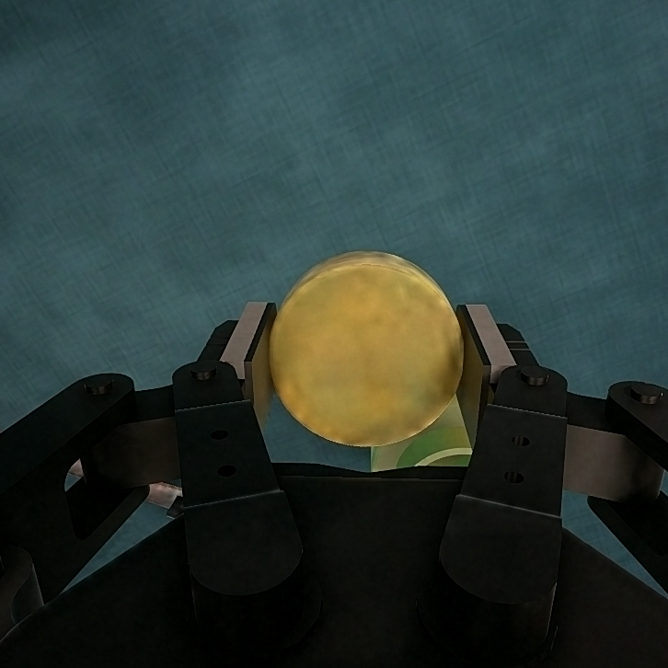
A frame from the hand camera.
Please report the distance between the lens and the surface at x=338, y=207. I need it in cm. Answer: 22.6 cm from the camera.
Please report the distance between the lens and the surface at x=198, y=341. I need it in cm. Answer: 24.8 cm from the camera.
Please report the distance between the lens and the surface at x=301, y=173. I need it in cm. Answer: 22.1 cm from the camera.
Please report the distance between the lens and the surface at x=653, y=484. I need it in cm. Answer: 11.2 cm from the camera.
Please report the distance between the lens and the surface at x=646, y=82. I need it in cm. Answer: 20.7 cm from the camera.
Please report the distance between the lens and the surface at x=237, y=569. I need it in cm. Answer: 6.4 cm from the camera.
